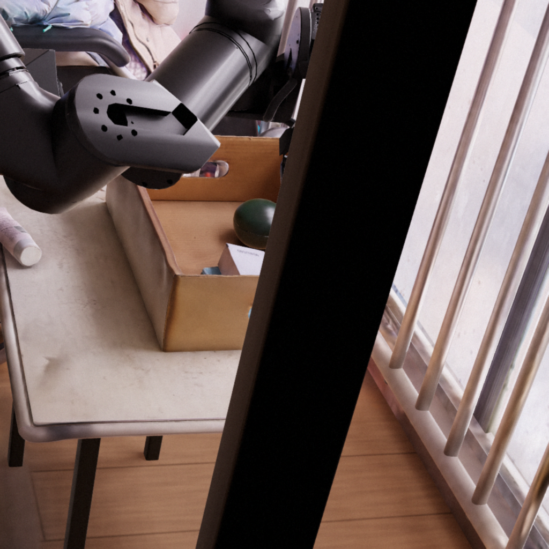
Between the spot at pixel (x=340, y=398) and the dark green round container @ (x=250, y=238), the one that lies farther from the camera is the dark green round container @ (x=250, y=238).
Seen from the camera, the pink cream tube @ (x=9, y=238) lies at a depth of one hundred sixty-one centimetres.
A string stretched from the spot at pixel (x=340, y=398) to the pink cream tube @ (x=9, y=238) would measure sixty-five centimetres.
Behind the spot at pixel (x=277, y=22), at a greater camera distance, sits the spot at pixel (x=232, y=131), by one hundred thirty centimetres.
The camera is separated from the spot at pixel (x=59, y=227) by one hundred seventy centimetres.
